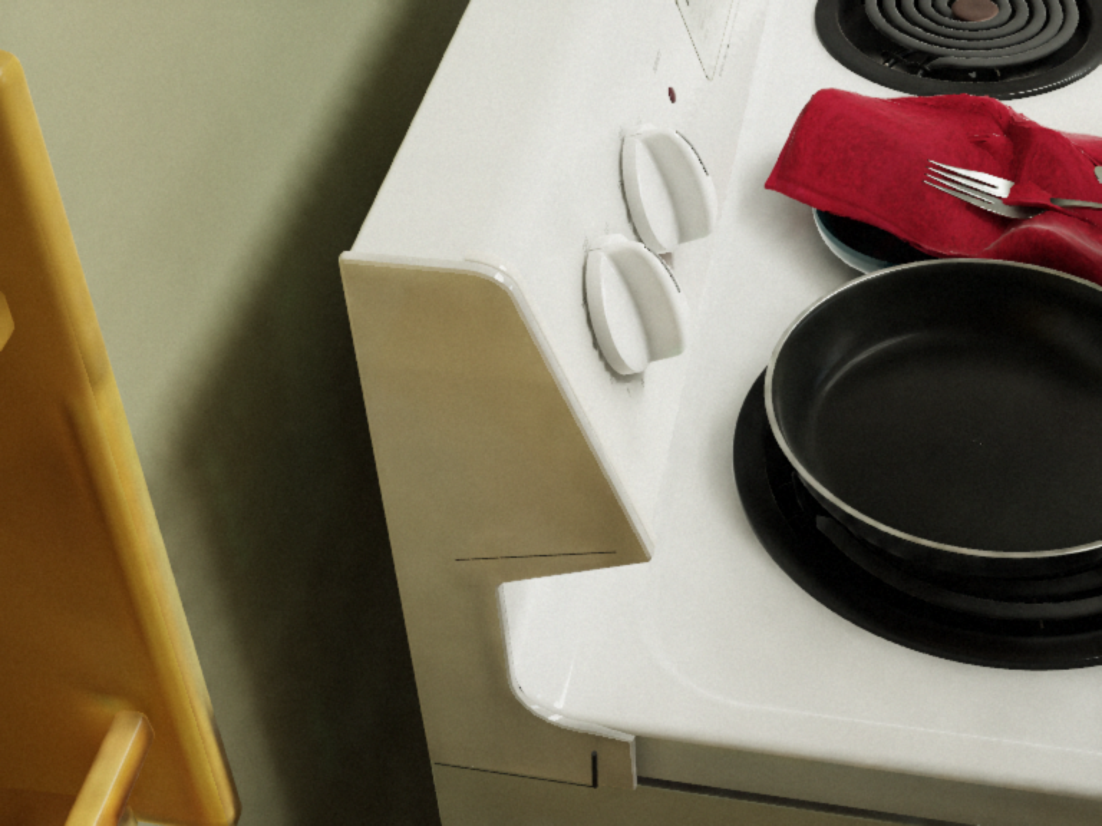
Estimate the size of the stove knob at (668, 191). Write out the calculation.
Physical span ≈ 5.0 cm
Edge pixels: (646, 123), (686, 242)
Span in the image = √((686 - 646)² + (242 - 123)²) = 126 px
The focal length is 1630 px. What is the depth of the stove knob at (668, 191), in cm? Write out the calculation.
Depth = focal length × physical span / span in the image = 1630 × 5.0 / 126 = 64.7 cm
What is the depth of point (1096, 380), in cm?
80.9
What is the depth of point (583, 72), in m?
0.617
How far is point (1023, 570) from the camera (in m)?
0.701
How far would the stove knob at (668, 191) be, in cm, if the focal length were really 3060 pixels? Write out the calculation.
Depth = focal length × physical span / span in the image = 3060 × 5.0 / 126 = 121.4 cm
